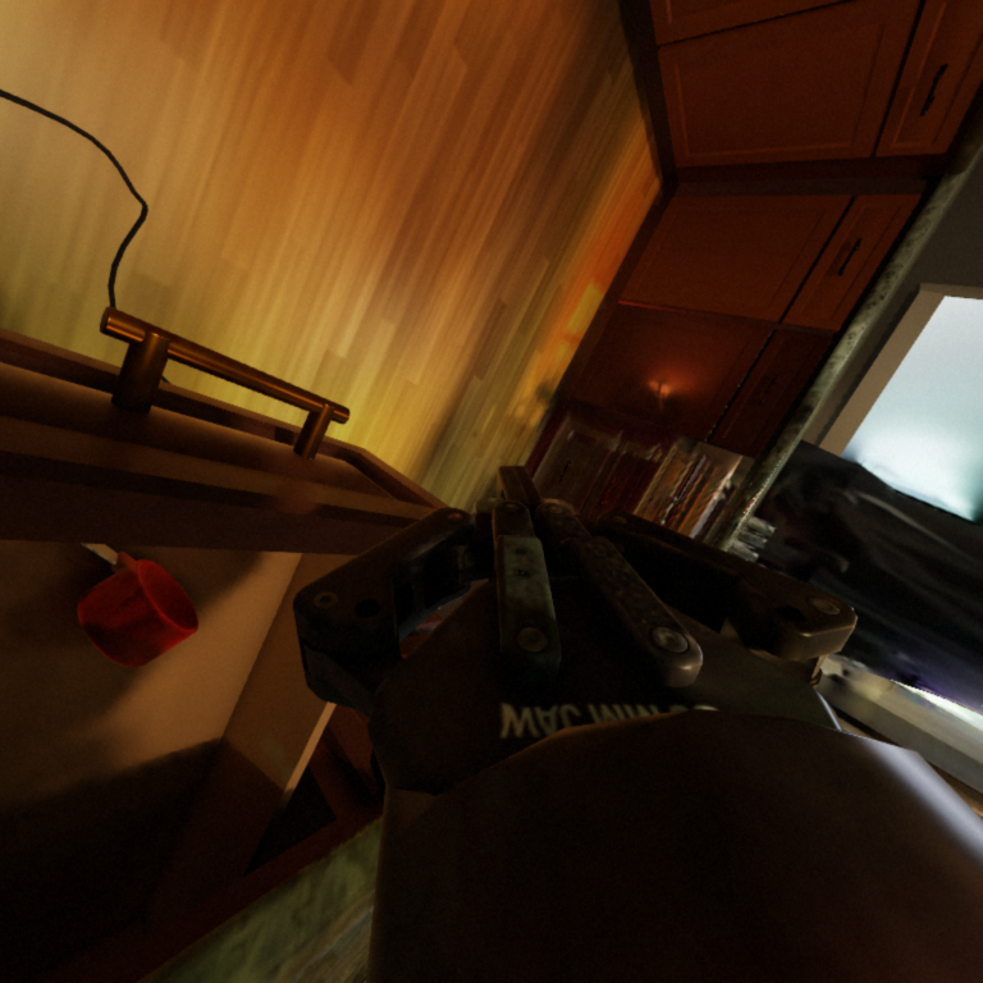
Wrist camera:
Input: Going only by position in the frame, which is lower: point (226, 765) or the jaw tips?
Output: In the frame, point (226, 765) appears lower than the jaw tips.
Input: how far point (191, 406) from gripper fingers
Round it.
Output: 17 cm in a straight line.
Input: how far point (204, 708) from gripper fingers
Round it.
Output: 32 cm in a straight line.
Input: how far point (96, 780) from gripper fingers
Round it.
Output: 36 cm in a straight line.
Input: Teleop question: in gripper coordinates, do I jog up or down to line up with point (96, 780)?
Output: It's down.
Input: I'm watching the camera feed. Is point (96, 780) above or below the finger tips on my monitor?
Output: In the picture, point (96, 780) is below the finger tips.
